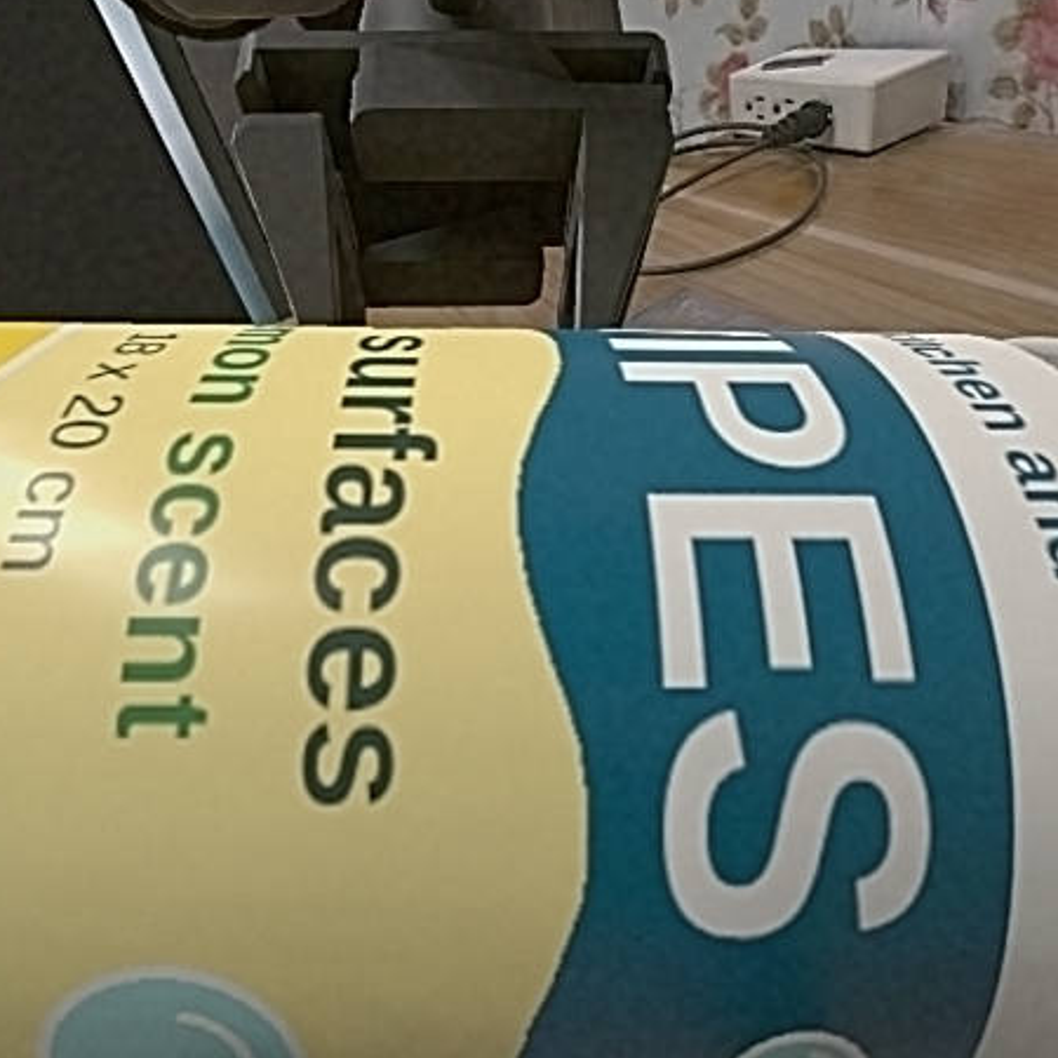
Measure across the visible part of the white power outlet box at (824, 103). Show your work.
True span ≈ 15.1 cm
Endpoints: (729, 103), (945, 103)
Apparent span = 945 − 729 = 216 px
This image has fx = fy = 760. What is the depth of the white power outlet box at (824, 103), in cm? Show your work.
Distance from the camera = focal length × true span ÷ apparent span = 760 × 15.1 ÷ 216 = 53.1 cm
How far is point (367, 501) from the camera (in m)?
0.074
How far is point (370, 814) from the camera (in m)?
0.066
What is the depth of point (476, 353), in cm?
9.2
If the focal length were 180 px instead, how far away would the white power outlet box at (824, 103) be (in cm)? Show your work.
Distance from the camera = focal length × true span ÷ apparent span = 180 × 15.1 ÷ 216 = 12.6 cm
